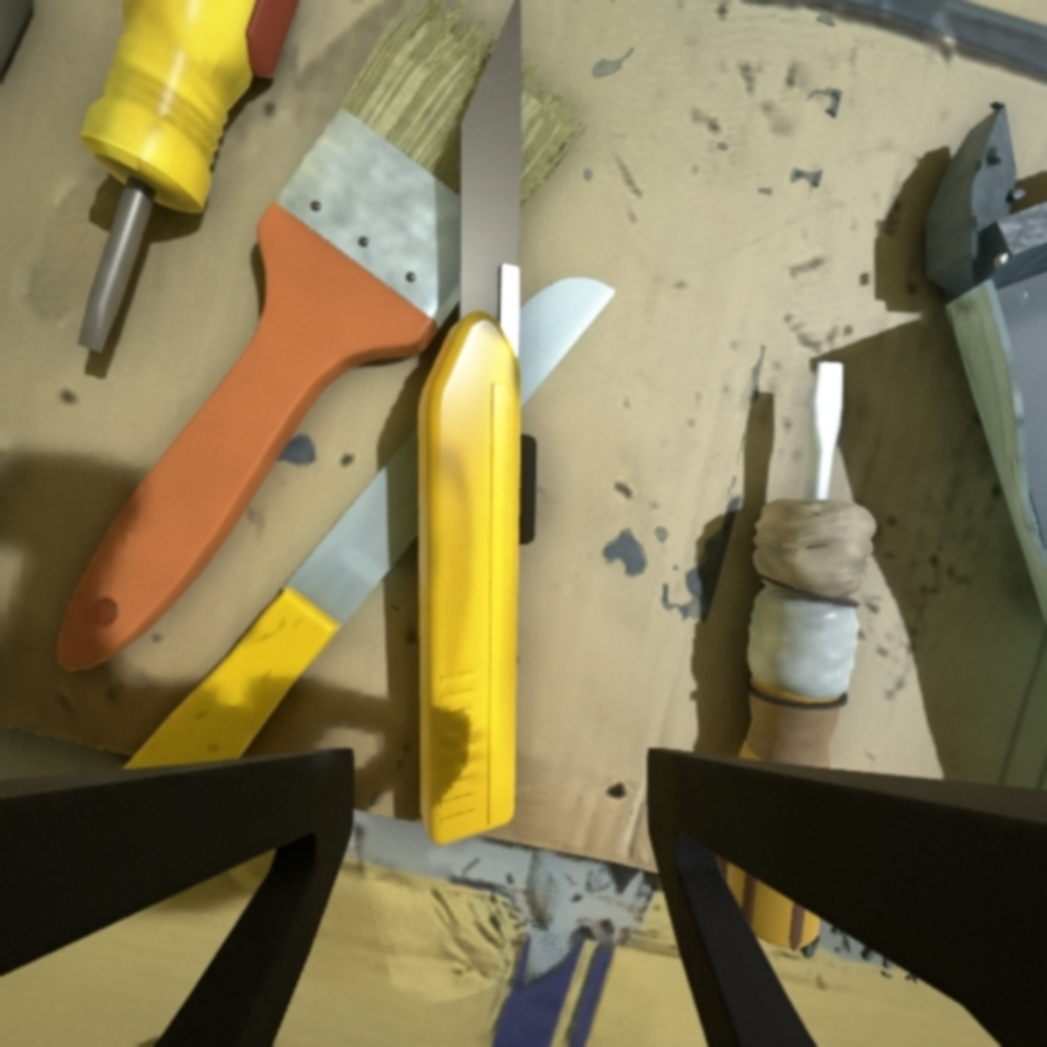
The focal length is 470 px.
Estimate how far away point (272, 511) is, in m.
0.144
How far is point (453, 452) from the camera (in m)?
0.119
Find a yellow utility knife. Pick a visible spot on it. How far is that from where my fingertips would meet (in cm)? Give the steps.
Where the fingertips would meet: pixel (500, 787), depth ~ 8.0 cm
Yellow utility knife: pixel (481, 583), depth ~ 12.6 cm
Ahead = object depth - fingertip depth = 12.6 - 8.0 = 4.6 cm
Right of the fingertips ~ -0.7 cm
Down from the fingertips ~ -2.9 cm
Straight-line distance = sqrt(ahead**2 + right**2 + down**2) = sqrt(4.6**2 + (-0.7)**2 + (-2.9)**2) = 5.5 cm
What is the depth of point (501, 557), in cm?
12.6
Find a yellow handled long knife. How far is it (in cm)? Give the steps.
Position in the image: (282, 630)
Opposite edges: (274, 600), (325, 644)
Size in the image = sqrt((325 - 274)**2 + (644 - 600)**2) = 67 px
True size ~ 1.9 cm
Depth = focal length * true size / size in the image = 470 * 1.9 / 67 = 13.3 cm
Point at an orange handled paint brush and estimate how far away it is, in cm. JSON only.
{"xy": [383, 159], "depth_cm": 13.0}
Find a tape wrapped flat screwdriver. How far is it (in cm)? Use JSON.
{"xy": [833, 543], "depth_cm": 12.1}
